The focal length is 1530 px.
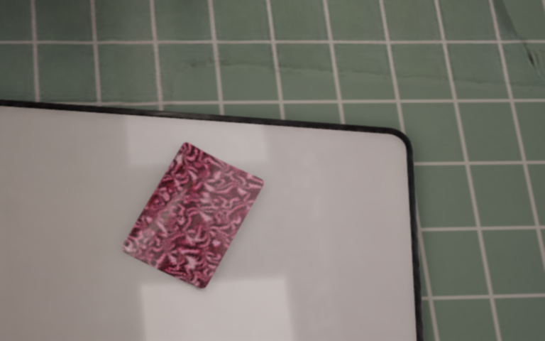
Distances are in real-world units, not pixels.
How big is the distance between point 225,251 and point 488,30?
254mm

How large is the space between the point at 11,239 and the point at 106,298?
0.066 metres

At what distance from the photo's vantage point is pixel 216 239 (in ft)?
2.988

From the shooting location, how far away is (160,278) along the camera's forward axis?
895mm

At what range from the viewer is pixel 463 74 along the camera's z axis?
1.006 metres

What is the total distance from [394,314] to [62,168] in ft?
0.715

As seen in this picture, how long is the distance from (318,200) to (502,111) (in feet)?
0.481

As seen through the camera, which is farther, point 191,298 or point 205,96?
point 205,96

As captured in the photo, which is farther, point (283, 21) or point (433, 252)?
point (283, 21)

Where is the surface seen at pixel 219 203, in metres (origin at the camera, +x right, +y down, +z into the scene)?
(-0.032, 0.020, 0.924)

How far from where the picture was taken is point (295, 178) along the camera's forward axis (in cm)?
94.2

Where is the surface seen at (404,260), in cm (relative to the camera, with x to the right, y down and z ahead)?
(8.0, 5.4, 92.5)

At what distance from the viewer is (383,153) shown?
37.85 inches

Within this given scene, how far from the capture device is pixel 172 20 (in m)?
0.993

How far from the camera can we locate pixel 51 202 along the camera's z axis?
909 mm

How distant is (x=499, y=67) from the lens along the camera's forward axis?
101.3 cm

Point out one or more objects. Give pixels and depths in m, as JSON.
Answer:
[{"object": "pink patterned rectangle", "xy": [174, 211], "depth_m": 0.918}]

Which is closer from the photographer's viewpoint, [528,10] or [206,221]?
[206,221]
